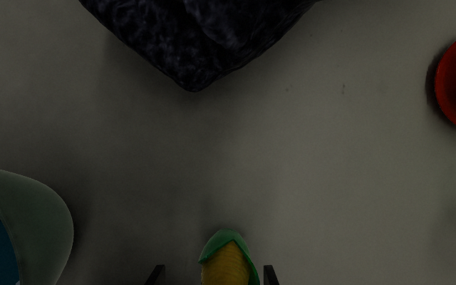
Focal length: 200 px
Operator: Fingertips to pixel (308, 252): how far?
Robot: 10.1 centimeters
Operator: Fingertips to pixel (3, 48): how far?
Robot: 31.2 centimeters
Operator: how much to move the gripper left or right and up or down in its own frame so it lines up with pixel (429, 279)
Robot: right 20.6 centimeters, down 3.4 centimeters
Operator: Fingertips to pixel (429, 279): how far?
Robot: 21.2 centimeters
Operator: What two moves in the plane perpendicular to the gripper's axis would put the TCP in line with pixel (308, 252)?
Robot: right 9.1 centimeters, down 1.1 centimeters
